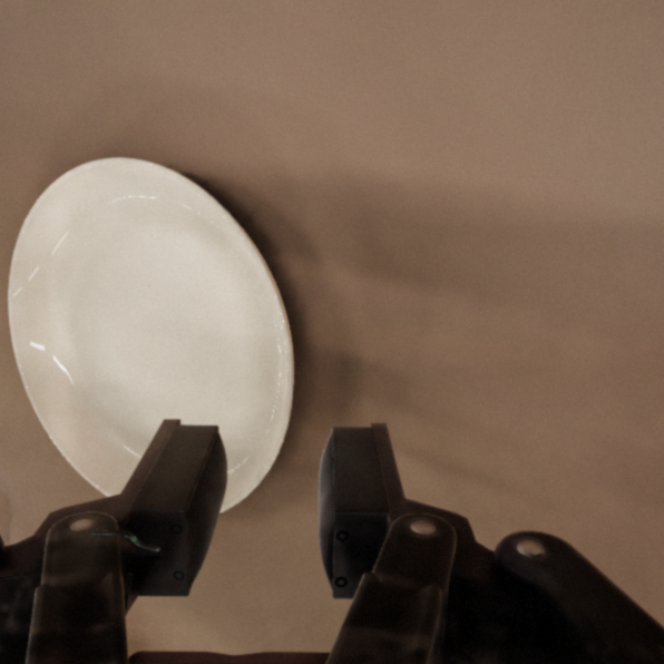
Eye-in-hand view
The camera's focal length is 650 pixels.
### Camera-to-plate at (169, 274) range?
351 millimeters

### Pixel (433, 238): more than 380 millimeters from the lens or not? Return a boolean.
False

### Order pixel (119, 386) and pixel (565, 313) by distance to the camera: which is closest?
Pixel (565, 313)

### What depth does the camera see pixel (608, 545) at?
279 millimeters

### In this picture, how far from the camera is pixel (345, 374)?
322 millimeters

